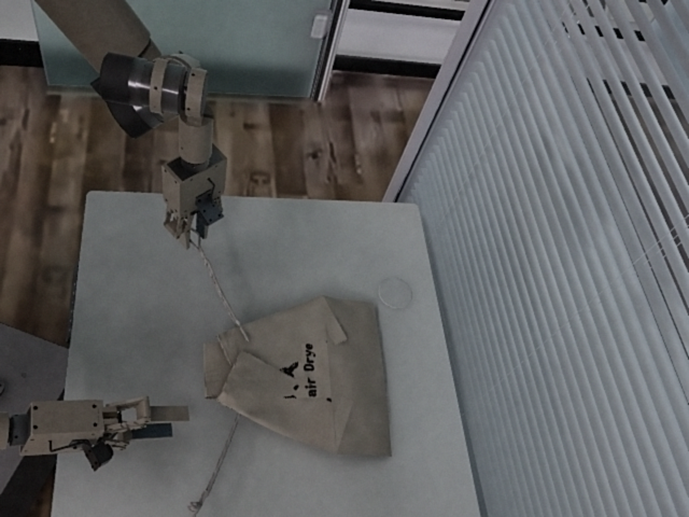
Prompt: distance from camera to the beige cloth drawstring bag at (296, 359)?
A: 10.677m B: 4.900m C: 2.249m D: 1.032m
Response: D

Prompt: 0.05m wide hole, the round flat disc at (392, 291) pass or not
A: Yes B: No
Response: B

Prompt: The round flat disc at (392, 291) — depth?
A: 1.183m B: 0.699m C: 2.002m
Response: A

